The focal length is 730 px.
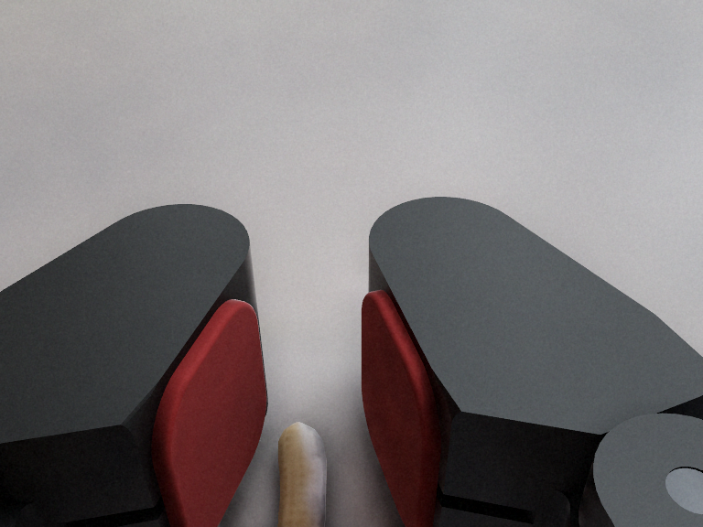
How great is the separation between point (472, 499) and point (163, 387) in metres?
0.044

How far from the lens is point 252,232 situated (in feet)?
0.554

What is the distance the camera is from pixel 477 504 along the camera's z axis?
102mm

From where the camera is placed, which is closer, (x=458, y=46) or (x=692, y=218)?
(x=692, y=218)

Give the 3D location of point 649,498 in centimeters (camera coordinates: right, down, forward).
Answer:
(3.2, 2.5, 7.8)

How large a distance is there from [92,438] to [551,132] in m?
0.139

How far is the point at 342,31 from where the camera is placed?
208mm

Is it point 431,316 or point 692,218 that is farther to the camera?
point 692,218

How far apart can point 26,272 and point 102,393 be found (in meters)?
0.082

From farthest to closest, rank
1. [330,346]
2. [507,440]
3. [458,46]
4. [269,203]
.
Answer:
1. [458,46]
2. [269,203]
3. [330,346]
4. [507,440]

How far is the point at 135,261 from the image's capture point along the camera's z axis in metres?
0.113

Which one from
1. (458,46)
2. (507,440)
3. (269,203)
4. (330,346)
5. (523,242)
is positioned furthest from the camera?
(458,46)

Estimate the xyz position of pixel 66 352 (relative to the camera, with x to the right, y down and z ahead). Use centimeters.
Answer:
(-3.8, 1.2, 9.8)

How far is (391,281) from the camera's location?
0.358 feet

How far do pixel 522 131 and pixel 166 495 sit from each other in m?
0.129

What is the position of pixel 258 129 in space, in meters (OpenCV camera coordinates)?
(-0.024, -0.034, 0.187)

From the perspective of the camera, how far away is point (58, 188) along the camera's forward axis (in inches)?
6.90

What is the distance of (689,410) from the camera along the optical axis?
9.2 cm

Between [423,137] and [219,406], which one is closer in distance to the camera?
[219,406]

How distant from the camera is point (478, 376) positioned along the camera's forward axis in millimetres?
94

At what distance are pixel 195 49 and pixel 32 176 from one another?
0.187 ft

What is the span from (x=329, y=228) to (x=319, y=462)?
57 mm

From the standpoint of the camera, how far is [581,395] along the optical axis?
9.1 centimetres
